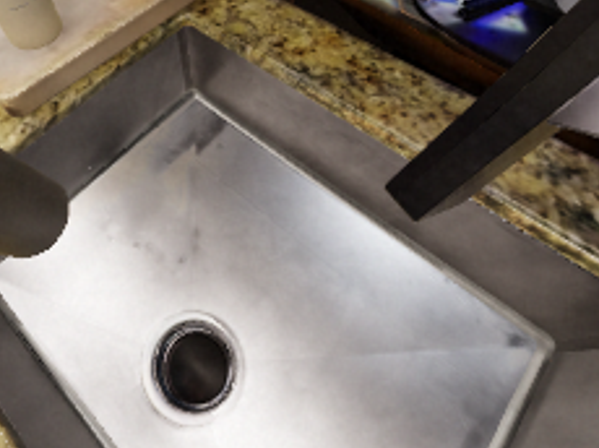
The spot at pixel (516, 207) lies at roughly 396mm from the camera.
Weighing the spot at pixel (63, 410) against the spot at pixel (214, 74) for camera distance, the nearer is the spot at pixel (63, 410).
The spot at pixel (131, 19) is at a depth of 374mm.
